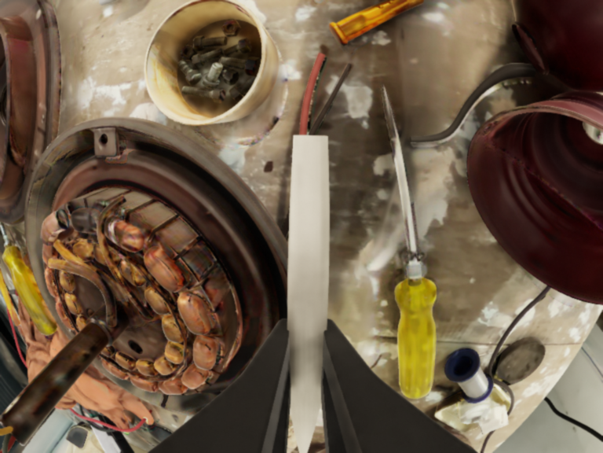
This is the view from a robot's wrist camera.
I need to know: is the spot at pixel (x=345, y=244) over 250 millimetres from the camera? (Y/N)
N

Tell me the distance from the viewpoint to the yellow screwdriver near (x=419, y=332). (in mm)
about 150 millimetres

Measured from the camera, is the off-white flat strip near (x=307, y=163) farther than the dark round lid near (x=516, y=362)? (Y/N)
N

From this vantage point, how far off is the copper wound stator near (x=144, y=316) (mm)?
about 124 millimetres

